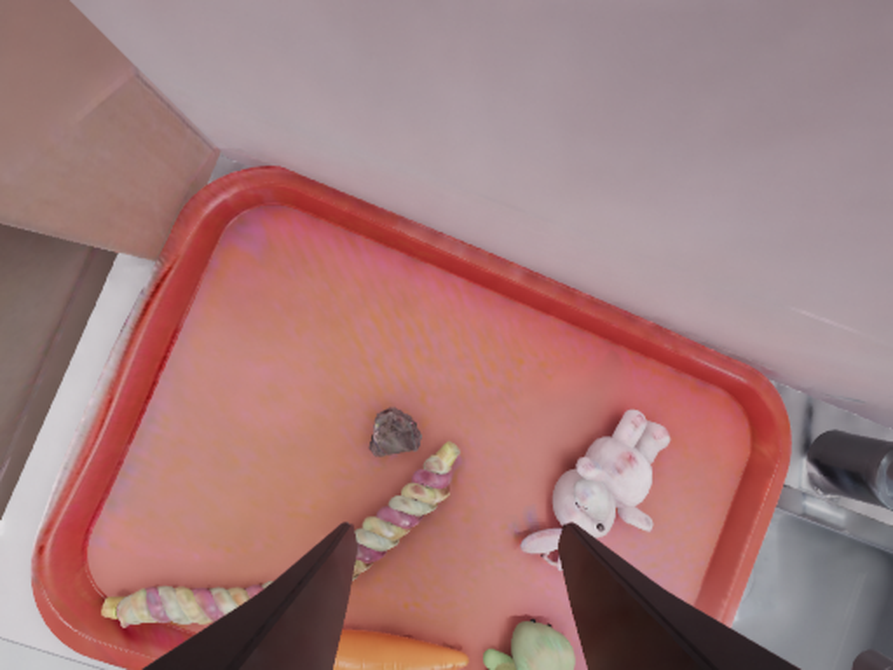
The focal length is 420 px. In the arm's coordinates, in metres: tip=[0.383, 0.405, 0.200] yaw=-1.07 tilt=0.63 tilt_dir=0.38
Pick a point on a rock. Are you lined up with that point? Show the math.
Rock: pixel (395, 430)
Spot straight below the gripper: (429, 419)
Offset right in the picture ≈ -0.021 m
Offset up in the picture ≈ 0.000 m
Picture right, in the arm's axes = (cos(yaw), sin(yaw)) = (cos(-1.07), sin(-1.07)) = (0.480, -0.877)
Picture up, in the arm's axes = (-sin(yaw), cos(yaw)) = (0.877, 0.480)
Move = offset right × picture right + offset up × picture up = -0.021 × (0.480, -0.877) + 0.000 × (0.877, 0.480) = (-0.010, 0.018) m
Goal = tip + move = (0.383, 0.405) + (-0.010, 0.018) = (0.373, 0.423) m
Length of the move = √((-0.010)² + 0.018²) = 0.021 m
Lined up (within 0.02 m)? 0.021 ≥ 0.02, so no
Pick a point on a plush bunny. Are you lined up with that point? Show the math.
Plush bunny: pixel (578, 496)
Spot straight below the gripper: (429, 419)
Offset right in the picture ≈ 0.084 m
Offset up in the picture ≈ -0.039 m
Picture right, in the arm's axes = (cos(yaw), sin(yaw)) = (cos(-1.07), sin(-1.07)) = (0.480, -0.877)
Picture up, in the arm's axes = (-sin(yaw), cos(yaw)) = (0.877, 0.480)
Move = offset right × picture right + offset up × picture up = 0.084 × (0.480, -0.877) + (-0.039) × (0.877, 0.480) = (0.006, -0.092) m
Goal = tip + move = (0.383, 0.405) + (0.006, -0.092) = (0.389, 0.313) m
Length of the move = √(0.006² + (-0.092)²) = 0.092 m
Lined up (within 0.02 m)? 0.092 ≥ 0.02, so no
